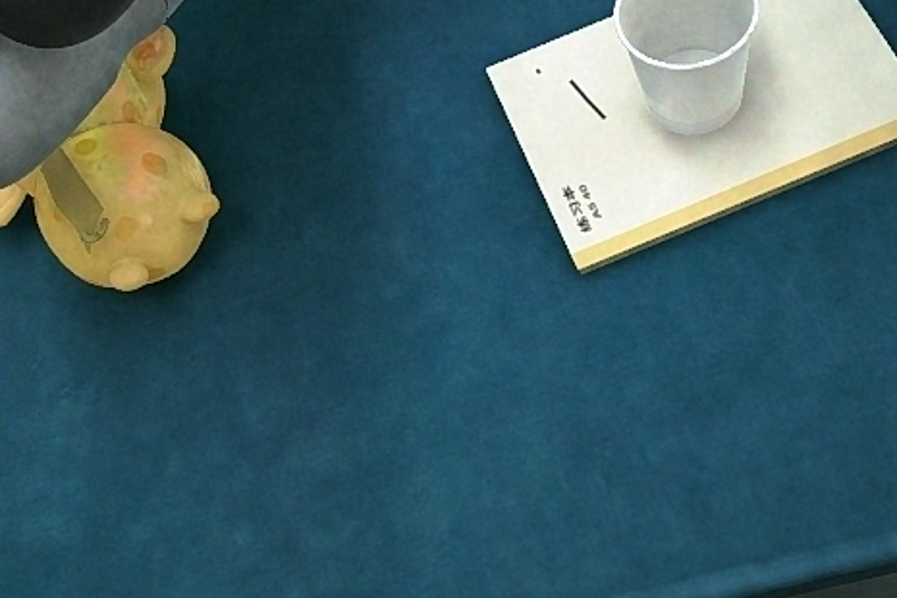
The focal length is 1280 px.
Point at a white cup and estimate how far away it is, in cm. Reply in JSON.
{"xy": [693, 47], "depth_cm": 72.1}
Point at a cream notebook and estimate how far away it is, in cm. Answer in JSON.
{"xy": [816, 107], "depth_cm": 69.4}
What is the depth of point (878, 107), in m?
0.69
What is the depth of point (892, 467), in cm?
60.0
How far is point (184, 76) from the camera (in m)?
0.81
